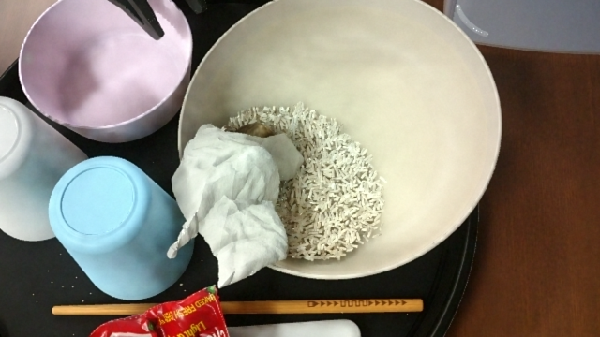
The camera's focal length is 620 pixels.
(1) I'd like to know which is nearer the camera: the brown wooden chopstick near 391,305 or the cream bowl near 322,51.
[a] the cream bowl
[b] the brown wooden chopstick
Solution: b
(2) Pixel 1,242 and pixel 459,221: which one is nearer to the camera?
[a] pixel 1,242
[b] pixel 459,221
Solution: b
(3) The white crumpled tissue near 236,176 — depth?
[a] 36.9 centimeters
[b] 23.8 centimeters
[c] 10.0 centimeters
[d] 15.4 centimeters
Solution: a
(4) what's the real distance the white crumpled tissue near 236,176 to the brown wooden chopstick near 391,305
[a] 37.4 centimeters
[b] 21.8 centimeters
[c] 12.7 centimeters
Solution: c
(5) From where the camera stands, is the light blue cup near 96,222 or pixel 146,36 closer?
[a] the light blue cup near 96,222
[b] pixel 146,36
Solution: a
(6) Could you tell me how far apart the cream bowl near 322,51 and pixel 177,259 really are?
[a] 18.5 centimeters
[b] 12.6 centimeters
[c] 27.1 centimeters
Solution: a
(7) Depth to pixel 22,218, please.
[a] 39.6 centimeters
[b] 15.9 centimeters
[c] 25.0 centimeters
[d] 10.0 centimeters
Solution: a
